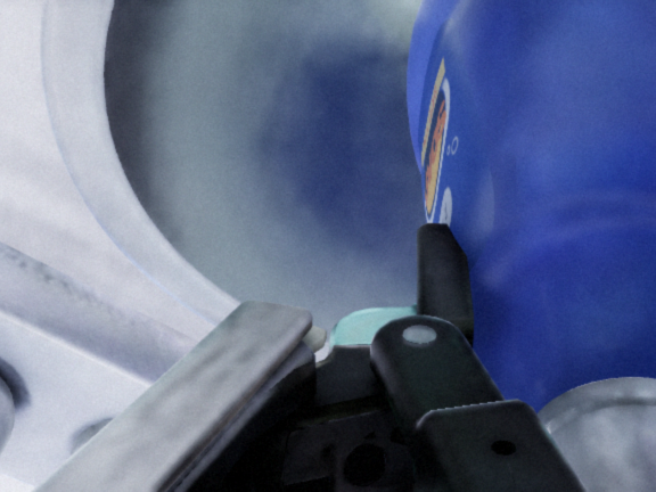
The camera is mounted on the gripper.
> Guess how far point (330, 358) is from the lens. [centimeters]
approx. 13.2 cm
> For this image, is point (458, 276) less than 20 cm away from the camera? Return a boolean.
true
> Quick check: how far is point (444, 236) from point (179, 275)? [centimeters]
approx. 8.5 cm
